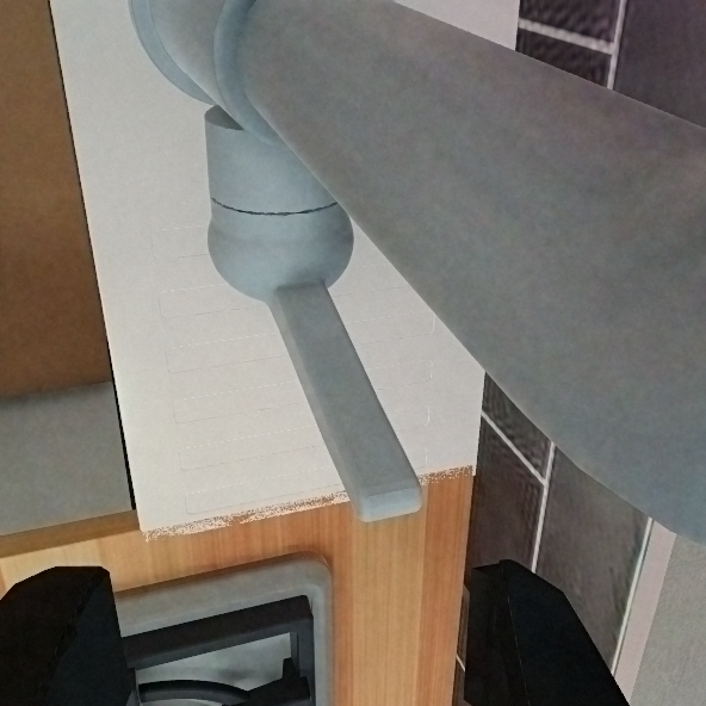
To bring the tool in line with point x=129, y=588, nudge it left.
In the eye-in-hand camera, the up/down gap between the gripper's aim and the tap lever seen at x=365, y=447 is 0.007m up.
Along the camera's viewing axis, the tap lever is 0.150m out.
